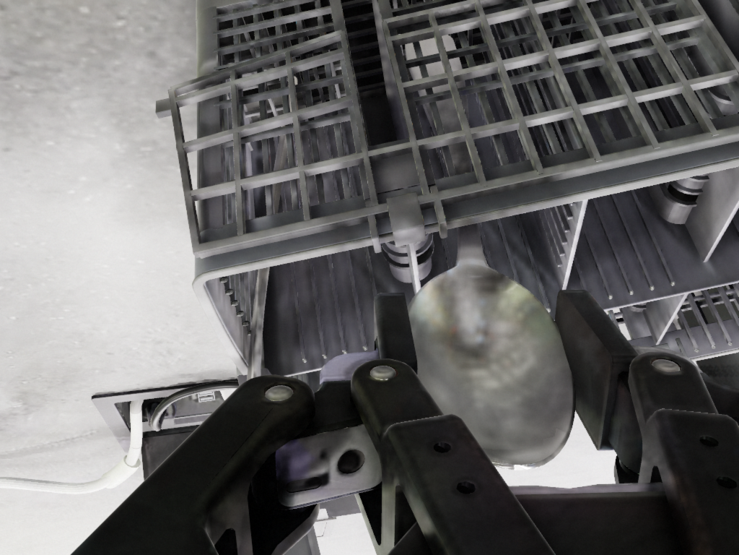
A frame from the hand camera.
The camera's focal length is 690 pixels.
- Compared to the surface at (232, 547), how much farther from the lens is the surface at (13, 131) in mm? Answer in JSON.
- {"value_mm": 180}
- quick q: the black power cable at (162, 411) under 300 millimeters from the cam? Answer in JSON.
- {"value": false}
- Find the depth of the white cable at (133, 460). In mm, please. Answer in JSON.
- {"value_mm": 580}
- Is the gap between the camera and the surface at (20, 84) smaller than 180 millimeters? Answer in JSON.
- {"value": false}
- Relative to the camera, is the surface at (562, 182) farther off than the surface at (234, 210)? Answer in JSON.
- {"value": false}
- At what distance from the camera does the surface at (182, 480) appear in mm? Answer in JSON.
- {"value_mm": 97}
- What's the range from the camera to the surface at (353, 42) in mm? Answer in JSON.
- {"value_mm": 272}
